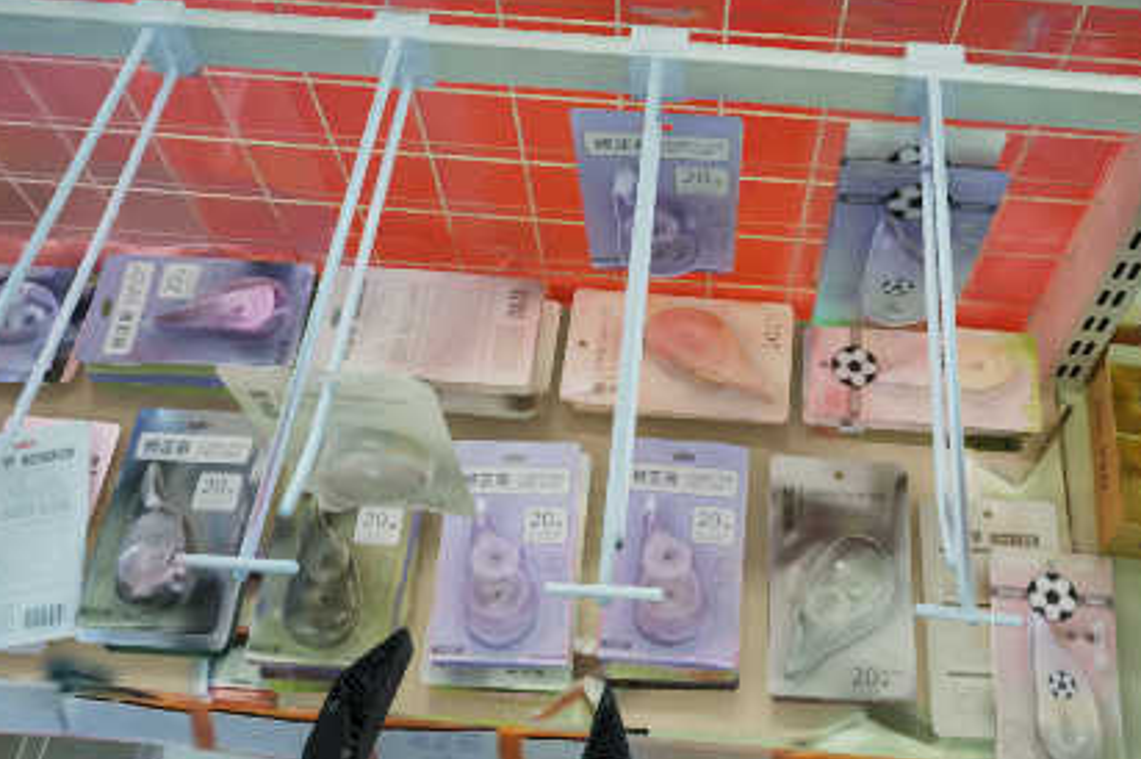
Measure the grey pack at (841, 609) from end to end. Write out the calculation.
Actual size ≈ 15.8 cm
Opposite edges: (841, 460), (841, 698)
Size in pixels = 698 - 460 = 238 px
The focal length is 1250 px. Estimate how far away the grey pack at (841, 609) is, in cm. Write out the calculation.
Depth = focal length × actual size / size in pixels = 1250 × 15.8 / 238 = 83.0 cm
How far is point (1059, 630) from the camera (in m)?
0.813
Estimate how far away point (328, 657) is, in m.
0.759
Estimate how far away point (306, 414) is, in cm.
56.9
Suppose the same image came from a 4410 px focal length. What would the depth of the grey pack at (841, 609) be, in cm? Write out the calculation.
Depth = focal length × actual size / size in pixels = 4410 × 15.8 / 238 = 292.8 cm
